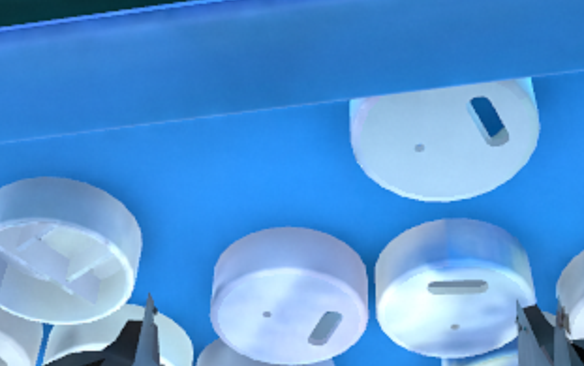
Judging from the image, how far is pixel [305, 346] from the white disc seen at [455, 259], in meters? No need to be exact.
0.03 meters
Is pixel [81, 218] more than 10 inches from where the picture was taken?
no
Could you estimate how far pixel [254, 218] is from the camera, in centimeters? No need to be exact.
15 centimeters
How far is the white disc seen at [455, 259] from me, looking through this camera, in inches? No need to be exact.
6 inches
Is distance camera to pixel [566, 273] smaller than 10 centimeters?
no
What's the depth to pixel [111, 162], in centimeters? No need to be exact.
14 centimeters
